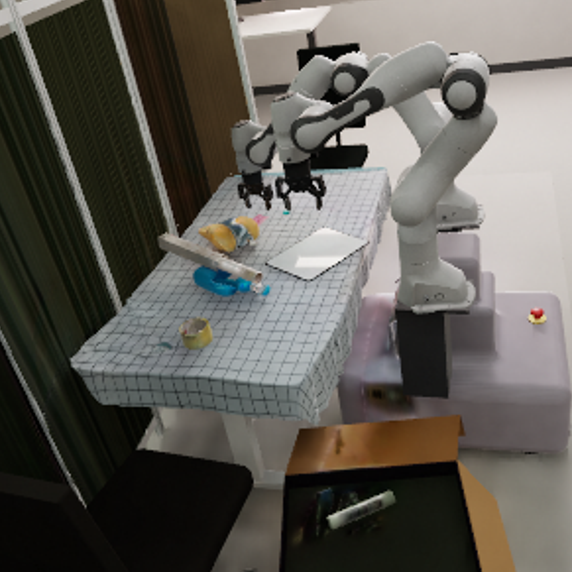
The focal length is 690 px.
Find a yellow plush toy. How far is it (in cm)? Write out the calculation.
Position in the image: (238, 234)
Opposite edges: (208, 240), (259, 227)
Apparent size = √((259 − 208)² + (240 − 227)²) = 53 px
True size ≈ 19.1 cm
Distance from the camera = focal length × true size / apparent size = 690 × 19.1 / 53 = 248.7 cm
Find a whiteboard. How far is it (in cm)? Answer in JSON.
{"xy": [321, 248], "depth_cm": 238.5}
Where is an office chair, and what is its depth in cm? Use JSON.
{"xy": [154, 510], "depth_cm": 177.4}
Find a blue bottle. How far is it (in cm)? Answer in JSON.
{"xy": [225, 286], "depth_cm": 219.2}
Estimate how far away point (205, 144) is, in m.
3.198
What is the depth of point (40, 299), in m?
1.976
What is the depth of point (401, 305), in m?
2.014
